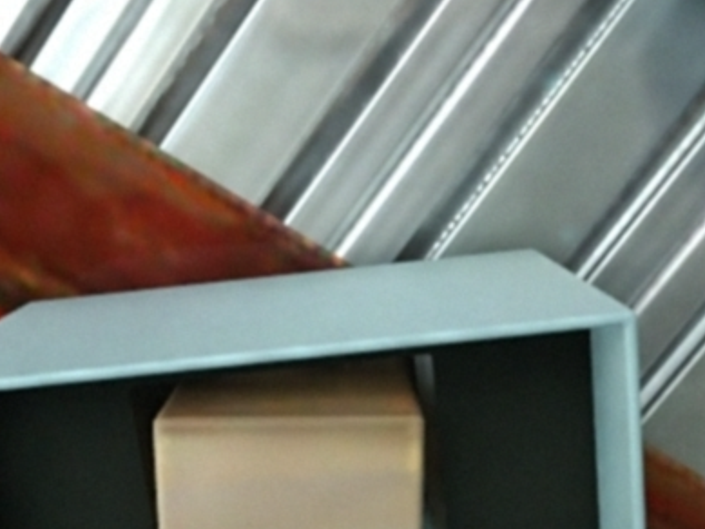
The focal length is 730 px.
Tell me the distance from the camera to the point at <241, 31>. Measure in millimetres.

197 mm

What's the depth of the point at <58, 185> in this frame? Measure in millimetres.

203 mm

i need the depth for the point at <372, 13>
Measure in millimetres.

197 mm

